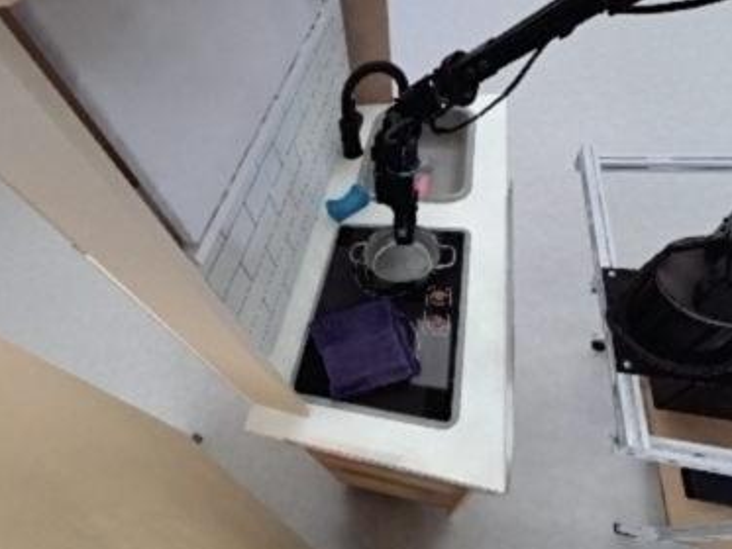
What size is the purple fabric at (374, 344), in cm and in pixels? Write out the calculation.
Physical span ≈ 10.3 cm
Opposite edges: (323, 361), (406, 335)
Span in pixels = sqrt((406 - 323)^2 + (361 - 335)^2) = 87 px
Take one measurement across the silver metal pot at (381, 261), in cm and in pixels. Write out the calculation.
Physical span ≈ 9.8 cm
Opposite edges: (372, 274), (435, 235)
Span in pixels = sqrt((435 - 372)^2 + (274 - 235)^2) = 74 px
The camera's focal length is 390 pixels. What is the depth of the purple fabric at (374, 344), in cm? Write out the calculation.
Distance from the camera = focal length * physical span / span in pixels = 390 * 10.3 / 87 = 46.2 cm
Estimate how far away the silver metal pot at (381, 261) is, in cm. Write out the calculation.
Distance from the camera = focal length * physical span / span in pixels = 390 * 9.8 / 74 = 51.6 cm
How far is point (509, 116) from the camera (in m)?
1.708
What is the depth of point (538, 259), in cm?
128.4
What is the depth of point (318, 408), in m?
0.454
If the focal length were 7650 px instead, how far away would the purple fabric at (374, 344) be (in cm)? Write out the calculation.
Distance from the camera = focal length * physical span / span in pixels = 7650 * 10.3 / 87 = 905.7 cm
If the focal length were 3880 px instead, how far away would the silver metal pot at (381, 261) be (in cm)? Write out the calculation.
Distance from the camera = focal length * physical span / span in pixels = 3880 * 9.8 / 74 = 513.8 cm
